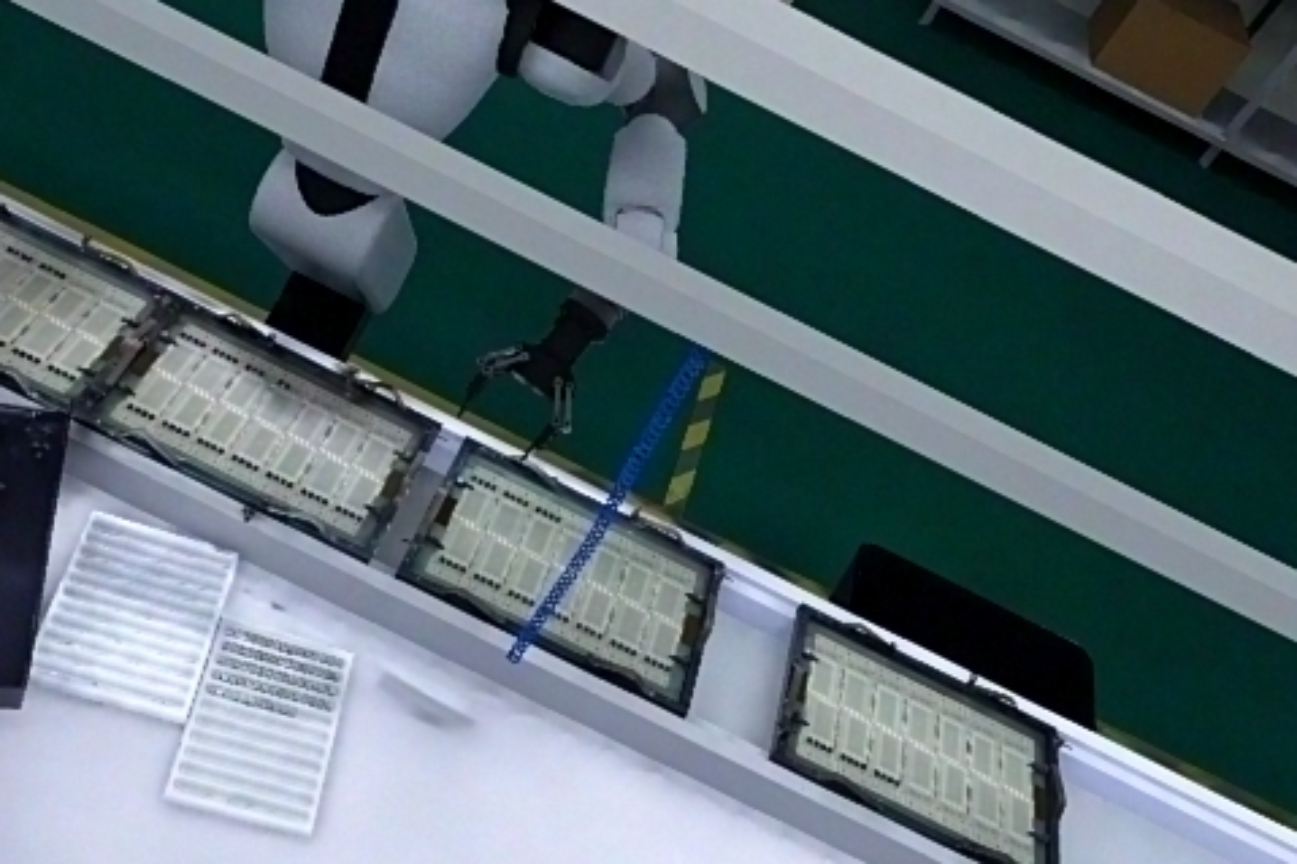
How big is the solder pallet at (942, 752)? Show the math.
True span: about 37.9 cm
Edge pixels: (785, 676), (1063, 811)
Span in pixels = sqrt((1063 - 785)^2 + (811 - 676)^2) = 309 px
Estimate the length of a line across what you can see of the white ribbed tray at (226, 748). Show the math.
True span: about 14.8 cm
Edge pixels: (192, 707), (332, 746)
Span in pixels = sqrt((332 - 192)^2 + (746 - 707)^2) = 145 px
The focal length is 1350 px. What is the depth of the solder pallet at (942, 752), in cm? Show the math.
Distance = focal length * true span / span in pixels = 1350 * 37.9 / 309 = 165.6 cm
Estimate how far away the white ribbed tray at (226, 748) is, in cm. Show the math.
Distance = focal length * true span / span in pixels = 1350 * 14.8 / 145 = 137.8 cm
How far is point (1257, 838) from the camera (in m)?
1.740
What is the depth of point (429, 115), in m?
1.582
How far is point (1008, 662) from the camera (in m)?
2.037
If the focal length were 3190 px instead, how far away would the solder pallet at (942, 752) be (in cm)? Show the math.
Distance = focal length * true span / span in pixels = 3190 * 37.9 / 309 = 391.3 cm
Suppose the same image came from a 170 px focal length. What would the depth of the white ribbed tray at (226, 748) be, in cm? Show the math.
Distance = focal length * true span / span in pixels = 170 * 14.8 / 145 = 17.4 cm
